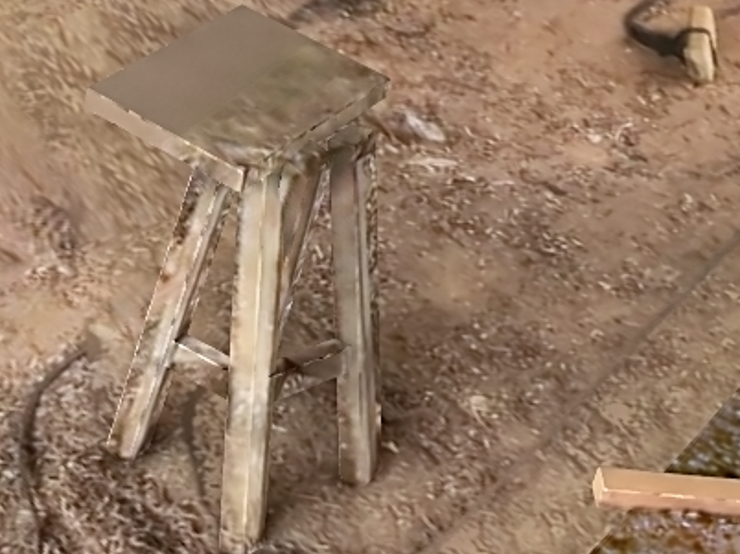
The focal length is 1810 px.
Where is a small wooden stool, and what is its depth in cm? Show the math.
Position in the image: (247, 105)
Edges: (228, 553), (239, 5)
Size in the image = √((239 - 228)² + (553 - 5)²) = 548 px
Physical size ≈ 59.3 cm
Depth = focal length · physical size / size in the image = 1810 · 59.3 / 548 = 195.9 cm
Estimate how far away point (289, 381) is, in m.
1.951
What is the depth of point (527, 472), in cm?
216.9
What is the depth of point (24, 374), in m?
2.162
